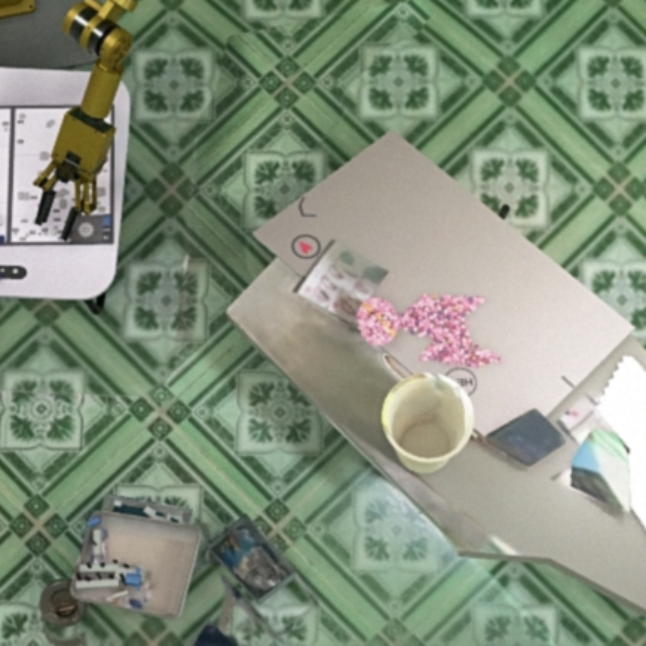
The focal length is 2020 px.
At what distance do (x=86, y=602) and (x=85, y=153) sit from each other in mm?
822

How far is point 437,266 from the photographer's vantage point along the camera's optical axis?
357.9 centimetres

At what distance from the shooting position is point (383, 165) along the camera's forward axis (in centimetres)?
363.4

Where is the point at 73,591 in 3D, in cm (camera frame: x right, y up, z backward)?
(-44.5, -48.0, -361.1)

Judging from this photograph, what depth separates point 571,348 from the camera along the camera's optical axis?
3.533 metres

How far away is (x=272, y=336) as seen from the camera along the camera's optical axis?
3.565 metres

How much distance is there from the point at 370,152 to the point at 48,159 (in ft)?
1.894

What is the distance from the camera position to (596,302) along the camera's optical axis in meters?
3.555

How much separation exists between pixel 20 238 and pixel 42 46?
0.536 m

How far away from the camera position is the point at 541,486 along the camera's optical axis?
3.481 meters

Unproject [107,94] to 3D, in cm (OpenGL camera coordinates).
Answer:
(-36.0, 38.2, -338.2)

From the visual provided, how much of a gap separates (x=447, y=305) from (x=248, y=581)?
24.36 inches

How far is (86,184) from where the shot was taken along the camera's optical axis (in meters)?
3.476

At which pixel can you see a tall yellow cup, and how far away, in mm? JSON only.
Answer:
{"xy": [412, 421], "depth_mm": 3494}

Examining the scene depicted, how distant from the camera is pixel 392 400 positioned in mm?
3337

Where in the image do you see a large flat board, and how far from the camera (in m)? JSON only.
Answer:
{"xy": [377, 214], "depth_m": 3.608}

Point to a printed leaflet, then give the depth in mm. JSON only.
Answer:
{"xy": [330, 290], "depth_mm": 3569}
